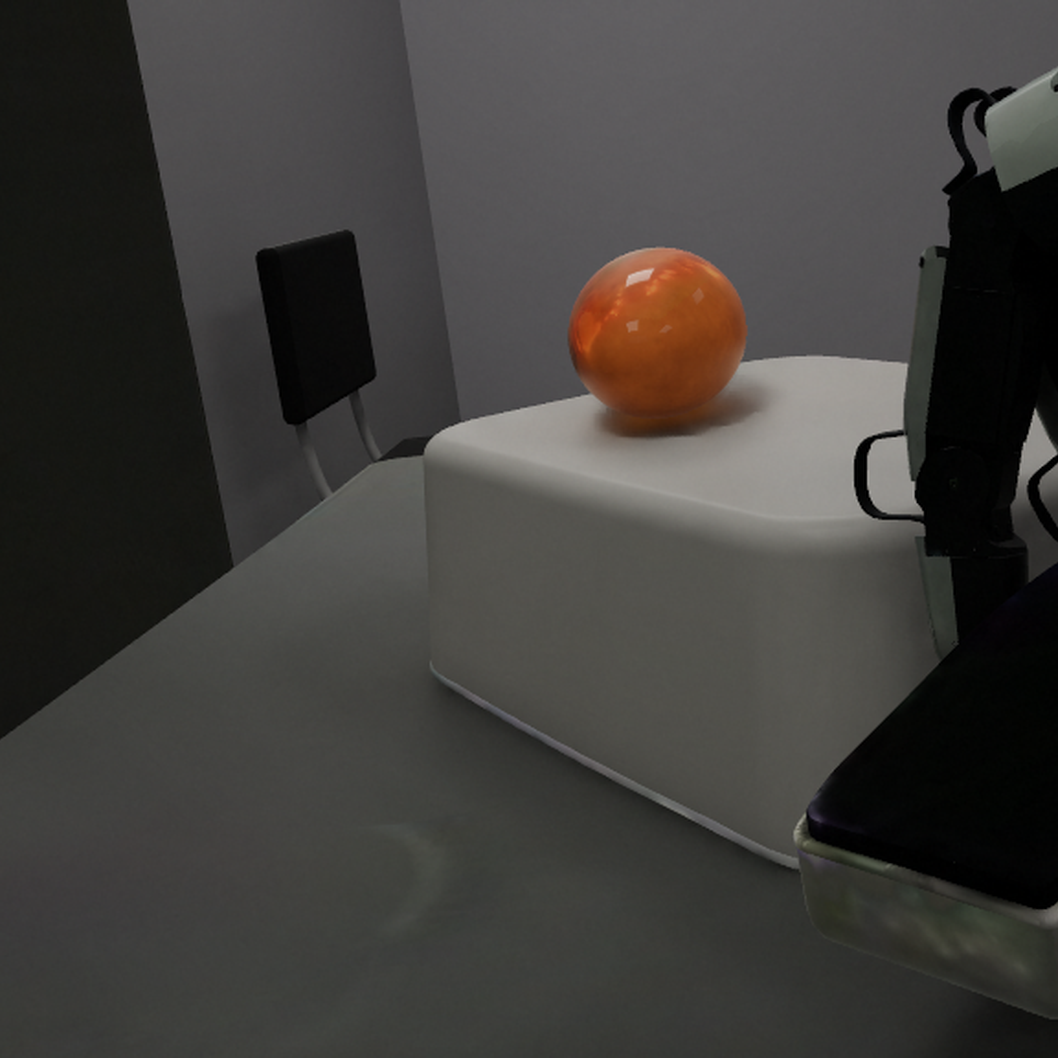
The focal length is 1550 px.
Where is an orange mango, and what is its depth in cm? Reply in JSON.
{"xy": [669, 348], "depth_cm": 49.5}
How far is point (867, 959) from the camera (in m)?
0.352
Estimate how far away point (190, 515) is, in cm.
110.5
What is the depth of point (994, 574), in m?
0.328
